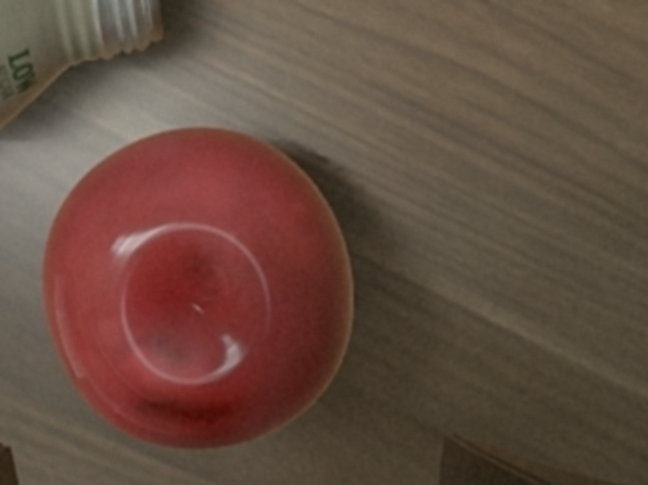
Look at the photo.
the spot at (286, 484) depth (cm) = 27.3
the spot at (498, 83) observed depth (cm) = 26.4
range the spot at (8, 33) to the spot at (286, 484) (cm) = 15.0
